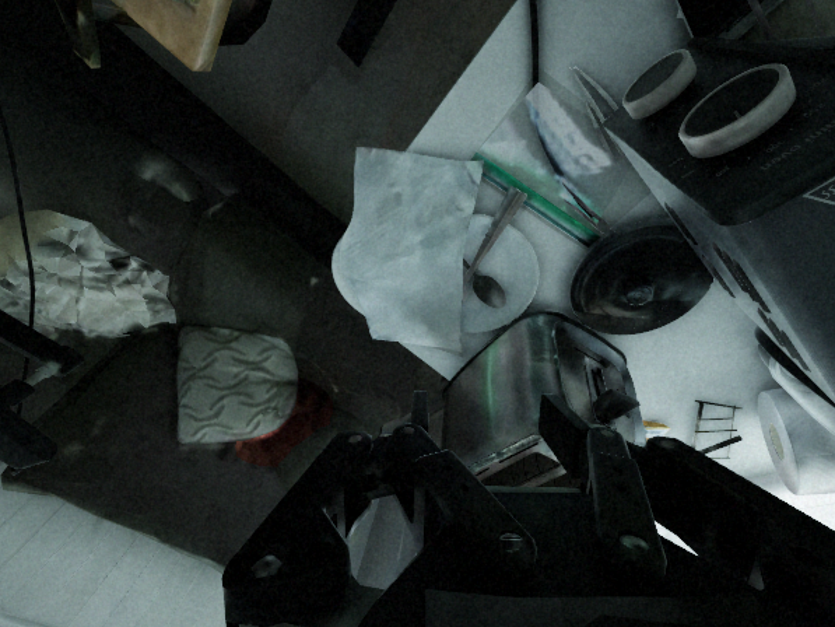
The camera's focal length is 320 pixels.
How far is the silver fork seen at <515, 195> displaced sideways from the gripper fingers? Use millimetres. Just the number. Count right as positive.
66

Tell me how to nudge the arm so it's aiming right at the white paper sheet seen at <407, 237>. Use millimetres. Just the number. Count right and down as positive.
-48, -102

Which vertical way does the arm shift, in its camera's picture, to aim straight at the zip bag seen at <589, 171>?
up

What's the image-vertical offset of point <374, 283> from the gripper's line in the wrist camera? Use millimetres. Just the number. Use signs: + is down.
-46

